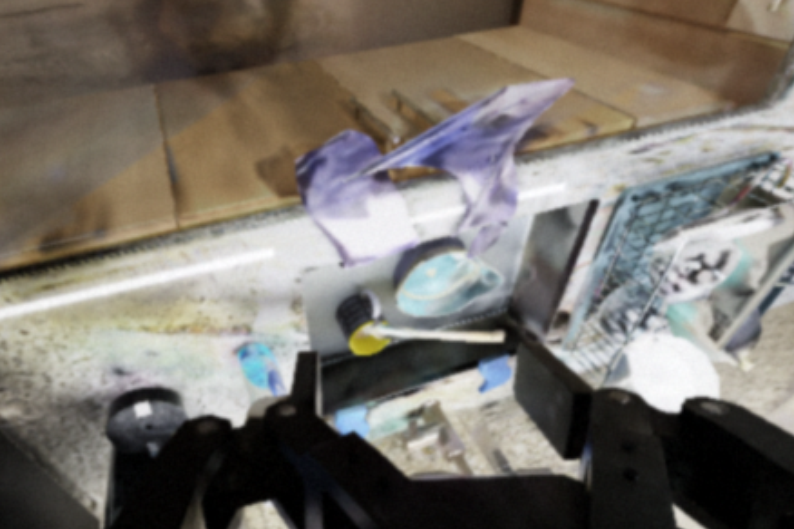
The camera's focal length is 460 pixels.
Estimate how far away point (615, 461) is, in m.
0.085
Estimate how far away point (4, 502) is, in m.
0.587
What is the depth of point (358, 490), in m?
0.079
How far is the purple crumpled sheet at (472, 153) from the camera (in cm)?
67.8
